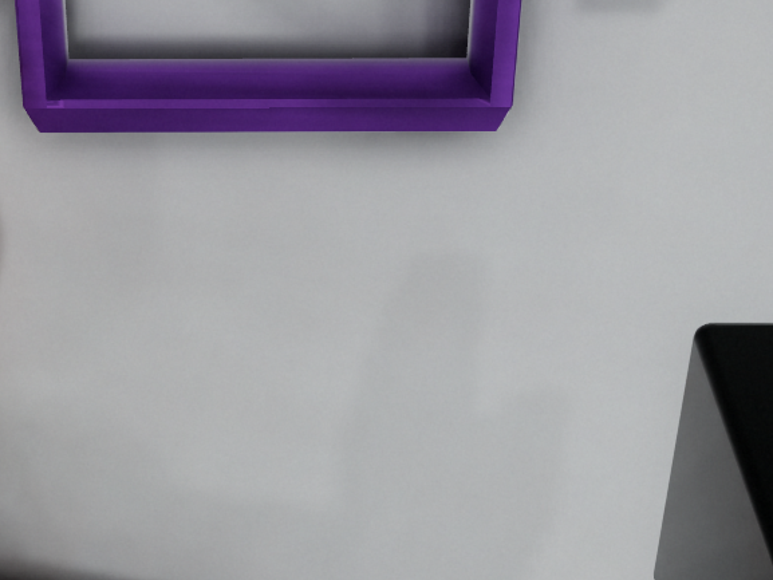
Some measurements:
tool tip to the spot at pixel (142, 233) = 2.3 in
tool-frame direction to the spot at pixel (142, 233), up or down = down
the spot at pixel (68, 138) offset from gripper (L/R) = 0.6 in left
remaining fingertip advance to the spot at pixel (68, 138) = 2.2 in
